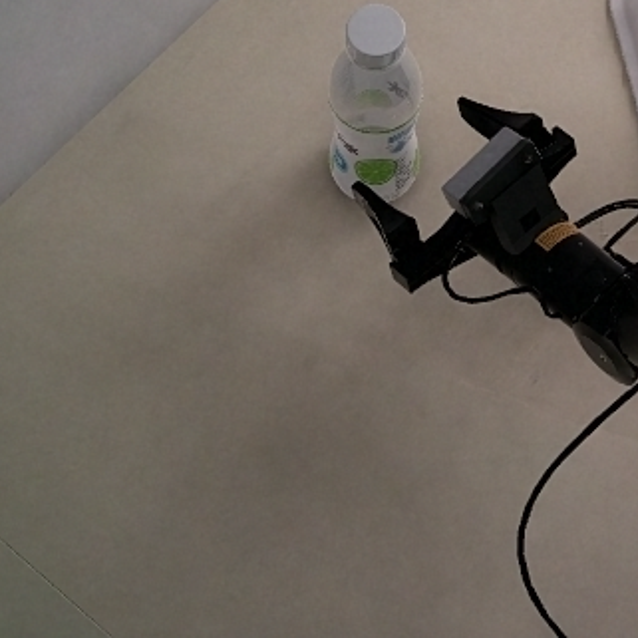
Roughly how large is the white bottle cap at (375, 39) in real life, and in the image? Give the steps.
Actual span ≈ 4.4 cm
Edges: (375, 4), (375, 67)
Span in pixels = 67 − 4 = 63 px
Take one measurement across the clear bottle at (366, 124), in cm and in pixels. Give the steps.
Actual span ≈ 5.8 cm
Edges: (334, 124), (414, 124)
Span in pixels = 414 − 334 = 80 px
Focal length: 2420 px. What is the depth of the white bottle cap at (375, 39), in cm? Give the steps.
Distance from the camera = focal length × actual span ÷ span in pixels = 2420 × 4.4 ÷ 63 = 169.0 cm
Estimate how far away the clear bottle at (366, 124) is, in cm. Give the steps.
Distance from the camera = focal length × actual span ÷ span in pixels = 2420 × 5.8 ÷ 80 = 175.4 cm
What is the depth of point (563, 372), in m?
1.802
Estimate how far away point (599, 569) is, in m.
1.742
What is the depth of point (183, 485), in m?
1.737
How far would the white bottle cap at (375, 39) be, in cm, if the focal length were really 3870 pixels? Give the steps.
Distance from the camera = focal length × actual span ÷ span in pixels = 3870 × 4.4 ÷ 63 = 270.3 cm
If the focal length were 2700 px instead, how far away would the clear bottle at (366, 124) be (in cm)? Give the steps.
Distance from the camera = focal length × actual span ÷ span in pixels = 2700 × 5.8 ÷ 80 = 195.8 cm
